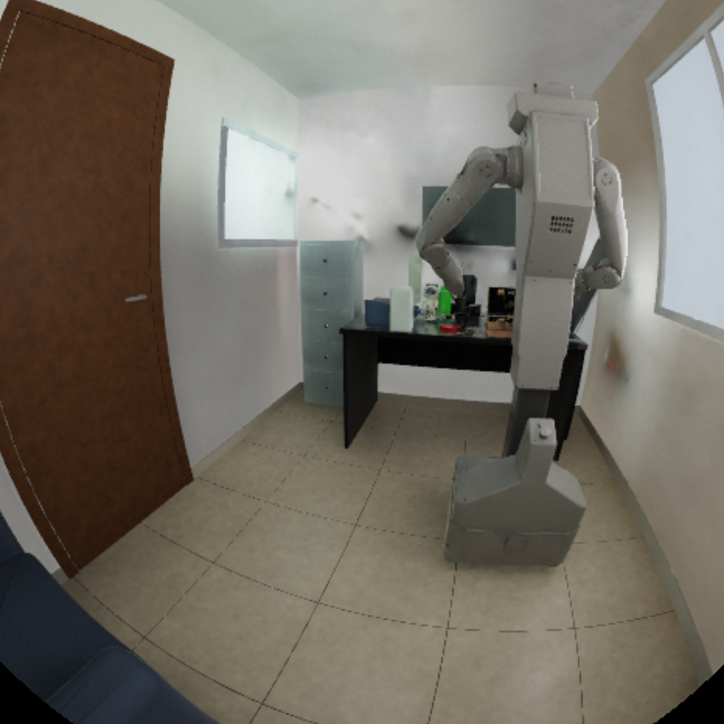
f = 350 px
distance camera the white storage container at 396,292
Answer in metres. A rough figure will do. Answer in a sentence. In this image, the depth of the white storage container at 396,292 is roughly 1.67 metres.
Tell me the distance from the camera to the spot at 550,249. Answer in metres. A rough figure will do. Answer in a sentence. The estimated depth of the spot at 550,249 from the camera is 0.90 metres.
Estimate the real-world distance between the spot at 142,417 and the white storage container at 396,292. Answer in metres. A rough figure will do. Reply in plain English. Straight-line distance, the spot at 142,417 to the white storage container at 396,292: 1.33 metres.
how far apart the spot at 535,277 and the spot at 123,414
Answer in metres. A rough figure will do. Answer in a sentence. A straight line from the spot at 535,277 to the spot at 123,414 would be 1.63 metres long.
ok so the spot at 123,414 and the spot at 497,207, which one is further away from the camera in this shot
Answer in a sentence. Seen from the camera, of the spot at 123,414 and the spot at 497,207 the further one is the spot at 497,207.
